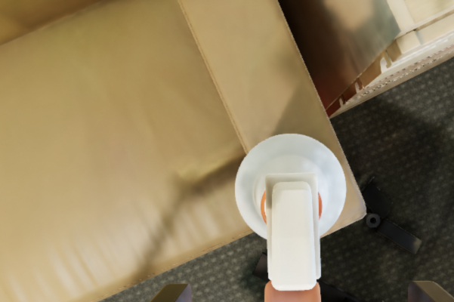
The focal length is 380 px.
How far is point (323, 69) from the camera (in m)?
0.770
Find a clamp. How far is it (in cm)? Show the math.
Location: (383, 226)
Endpoints: (361, 188), (408, 252)
Span in pixels = √((408 − 361)² + (252 − 188)²) = 79 px
True span ≈ 24.1 cm
Depth = focal length × true span ÷ span in pixels = 380 × 24.1 ÷ 79 = 115.9 cm
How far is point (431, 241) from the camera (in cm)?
115.9
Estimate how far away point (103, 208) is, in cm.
65.4
